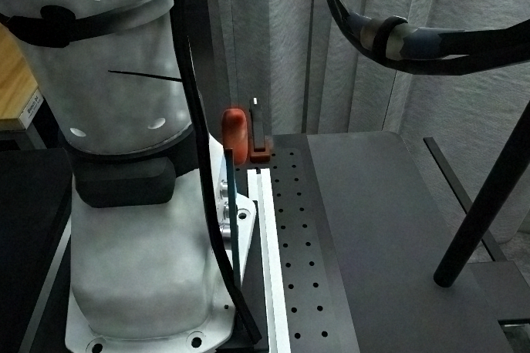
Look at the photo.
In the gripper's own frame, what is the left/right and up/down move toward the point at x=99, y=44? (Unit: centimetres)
left: 9.6 cm and up: 12.5 cm

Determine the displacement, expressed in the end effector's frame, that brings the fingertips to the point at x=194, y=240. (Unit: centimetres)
left: 5.7 cm, down: 1.3 cm and forward: 14.5 cm

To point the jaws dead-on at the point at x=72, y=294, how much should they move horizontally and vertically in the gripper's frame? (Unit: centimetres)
left: 17.2 cm and down: 7.8 cm

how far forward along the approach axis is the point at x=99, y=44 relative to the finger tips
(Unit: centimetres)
~8.9 cm

